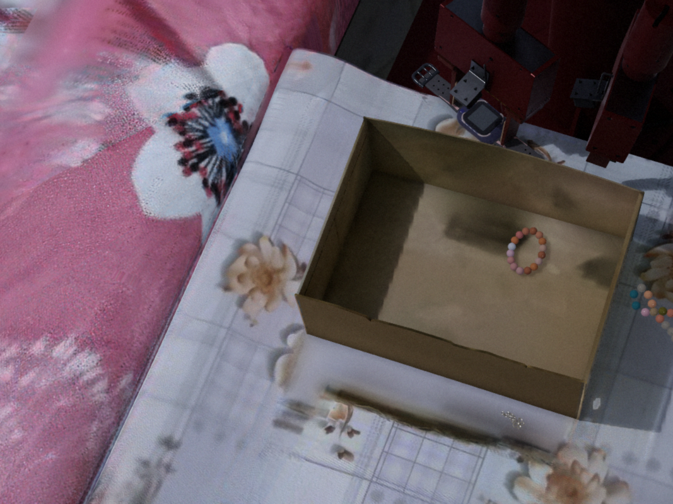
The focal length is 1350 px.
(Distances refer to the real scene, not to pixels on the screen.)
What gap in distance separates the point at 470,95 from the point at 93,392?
533mm

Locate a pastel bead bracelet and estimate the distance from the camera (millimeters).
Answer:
(510, 259), 1533 millimeters

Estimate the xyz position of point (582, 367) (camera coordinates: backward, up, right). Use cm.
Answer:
(-148.5, -12.7, 26.9)

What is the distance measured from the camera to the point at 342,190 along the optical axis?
1485mm

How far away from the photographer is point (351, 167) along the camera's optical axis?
1496mm

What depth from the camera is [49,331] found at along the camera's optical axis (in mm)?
1512

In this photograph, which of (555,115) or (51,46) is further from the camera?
(555,115)

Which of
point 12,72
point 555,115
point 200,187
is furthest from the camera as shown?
point 555,115

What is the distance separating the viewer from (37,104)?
166.6 centimetres

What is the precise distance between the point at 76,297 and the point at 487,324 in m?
0.463

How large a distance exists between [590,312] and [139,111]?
1.916ft

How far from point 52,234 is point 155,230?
12.0cm

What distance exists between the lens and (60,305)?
152.3cm

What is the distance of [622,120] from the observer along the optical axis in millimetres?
1367

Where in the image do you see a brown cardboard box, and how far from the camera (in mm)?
(415, 243), 1563 mm

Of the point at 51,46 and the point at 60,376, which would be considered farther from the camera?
the point at 51,46

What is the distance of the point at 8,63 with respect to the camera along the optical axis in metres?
1.720

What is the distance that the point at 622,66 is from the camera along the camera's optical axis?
139.3cm

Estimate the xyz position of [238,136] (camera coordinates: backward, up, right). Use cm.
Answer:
(-162.5, 13.9, -11.7)
